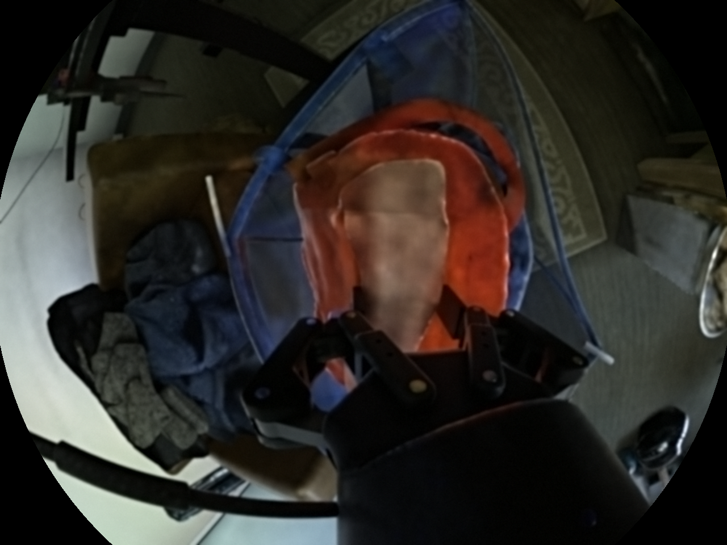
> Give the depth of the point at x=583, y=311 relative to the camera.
140 millimeters.
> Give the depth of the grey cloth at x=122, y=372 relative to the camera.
234 millimeters.
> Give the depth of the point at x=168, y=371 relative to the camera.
329 millimeters.
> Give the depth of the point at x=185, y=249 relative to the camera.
408 millimeters.
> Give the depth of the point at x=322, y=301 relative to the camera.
228 millimeters.
